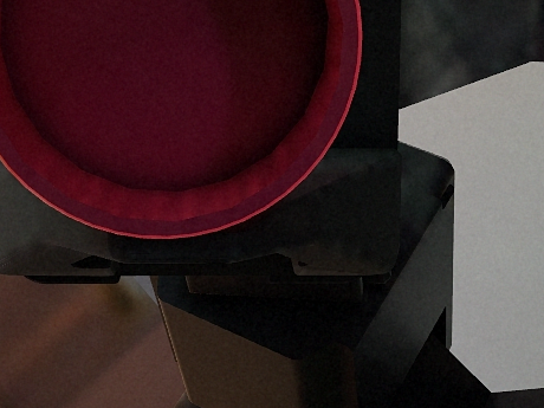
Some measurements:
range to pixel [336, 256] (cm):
18.5
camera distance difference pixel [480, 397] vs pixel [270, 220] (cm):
41.5
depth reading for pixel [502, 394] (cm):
55.9
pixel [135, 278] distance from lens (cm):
137.4
